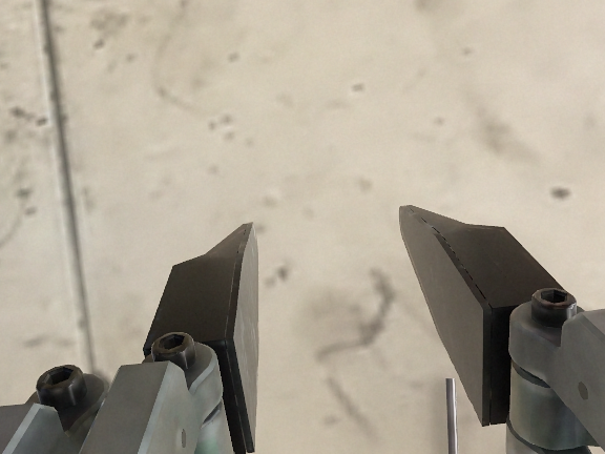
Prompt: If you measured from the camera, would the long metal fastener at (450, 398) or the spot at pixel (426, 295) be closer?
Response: the spot at pixel (426, 295)

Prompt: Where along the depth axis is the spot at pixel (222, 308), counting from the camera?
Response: ~3.4 inches

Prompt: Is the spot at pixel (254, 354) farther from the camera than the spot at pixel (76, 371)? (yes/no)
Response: yes

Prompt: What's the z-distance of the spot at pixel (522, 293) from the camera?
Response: ~3.2 inches

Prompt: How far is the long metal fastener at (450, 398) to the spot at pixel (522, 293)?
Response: ~5.8 inches

